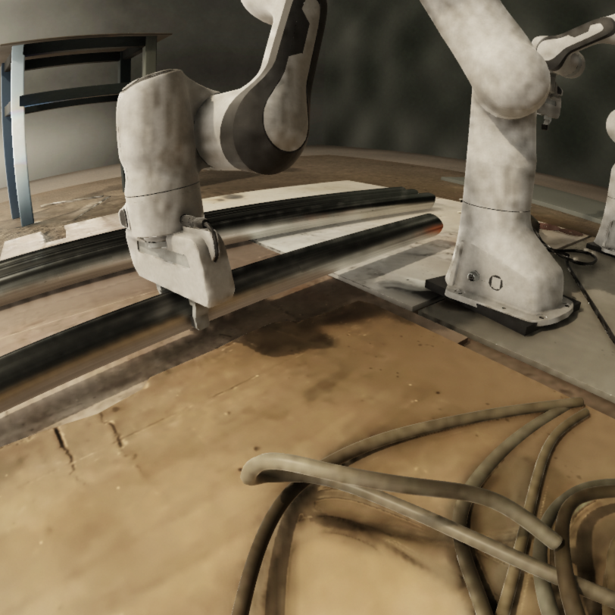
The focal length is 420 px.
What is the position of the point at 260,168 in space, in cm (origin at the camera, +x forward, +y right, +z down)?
(41.9, -5.1, -14.2)

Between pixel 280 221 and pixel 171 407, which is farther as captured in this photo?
pixel 280 221

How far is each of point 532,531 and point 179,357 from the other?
41.8cm

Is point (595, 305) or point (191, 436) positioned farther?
point (595, 305)

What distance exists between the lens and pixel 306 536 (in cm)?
25.8

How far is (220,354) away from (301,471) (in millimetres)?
292

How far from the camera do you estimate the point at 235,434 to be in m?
0.36

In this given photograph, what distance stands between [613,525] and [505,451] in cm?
11.4

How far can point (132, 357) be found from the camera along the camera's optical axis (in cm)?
49.7

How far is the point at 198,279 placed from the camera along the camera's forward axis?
0.42 meters

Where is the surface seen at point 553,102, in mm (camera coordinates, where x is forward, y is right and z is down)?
(1040, 732, -649)

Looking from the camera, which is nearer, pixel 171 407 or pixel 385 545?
pixel 385 545

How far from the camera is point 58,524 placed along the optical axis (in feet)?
0.84

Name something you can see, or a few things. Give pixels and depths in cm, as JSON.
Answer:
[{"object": "dark grey metal pipe", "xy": [66, 348], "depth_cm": 39.6}]

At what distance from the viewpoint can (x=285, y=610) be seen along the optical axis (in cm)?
20.6

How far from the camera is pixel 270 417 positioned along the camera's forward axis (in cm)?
37.6

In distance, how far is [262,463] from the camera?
0.22 metres

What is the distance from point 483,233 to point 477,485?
0.41 metres
